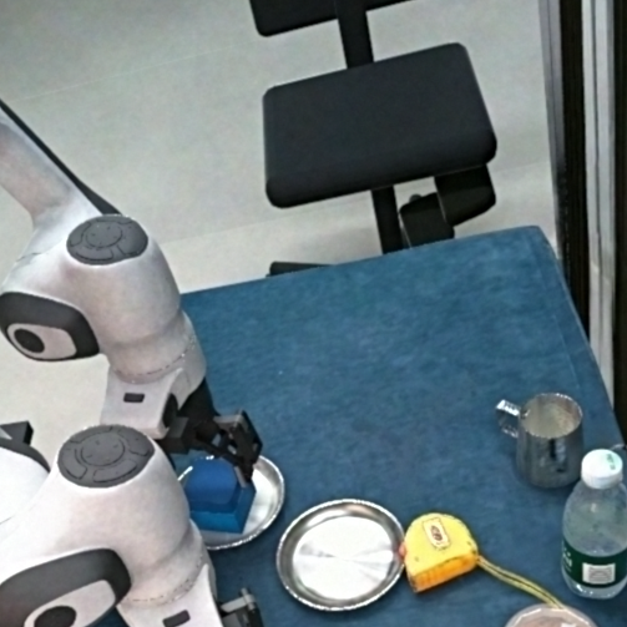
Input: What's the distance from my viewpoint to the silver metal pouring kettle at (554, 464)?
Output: 1.038 m
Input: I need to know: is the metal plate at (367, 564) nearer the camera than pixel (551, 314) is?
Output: Yes
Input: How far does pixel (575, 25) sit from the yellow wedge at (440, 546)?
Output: 0.792 m
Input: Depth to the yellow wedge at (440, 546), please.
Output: 0.991 m
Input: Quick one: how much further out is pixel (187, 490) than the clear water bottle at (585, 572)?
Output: 0.149 m
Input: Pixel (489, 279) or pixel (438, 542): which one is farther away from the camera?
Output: Pixel (489, 279)
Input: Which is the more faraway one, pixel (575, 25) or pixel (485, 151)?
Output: Pixel (485, 151)
